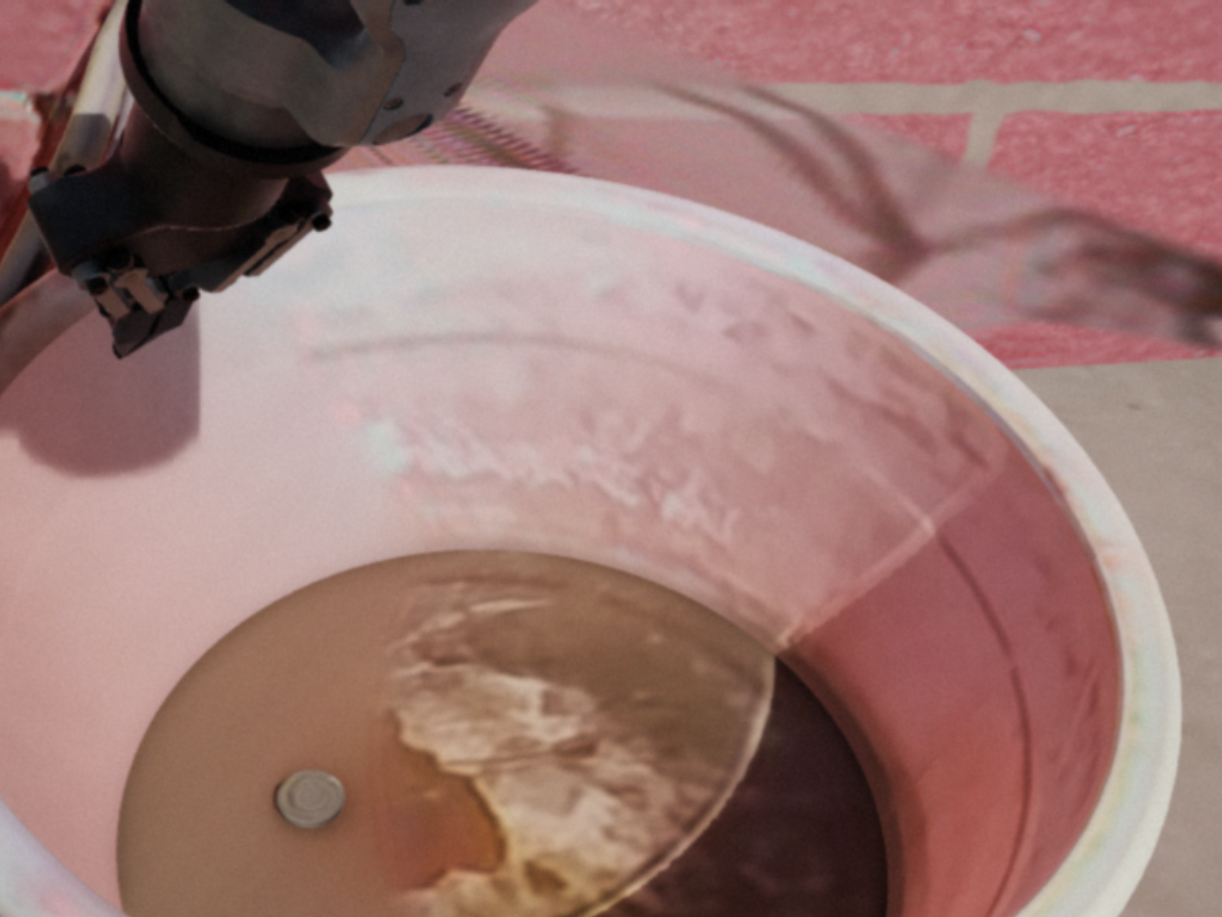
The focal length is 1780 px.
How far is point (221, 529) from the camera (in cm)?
80.7
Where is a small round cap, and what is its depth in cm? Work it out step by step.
Pixel: (305, 790)
Opposite edges: (276, 799), (344, 799)
Apparent size = 344 - 276 = 68 px
Real size ≈ 2.8 cm
Distance = focal length * real size / apparent size = 1780 * 2.8 / 68 = 73.3 cm
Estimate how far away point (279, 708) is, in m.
0.80
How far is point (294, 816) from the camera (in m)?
0.75
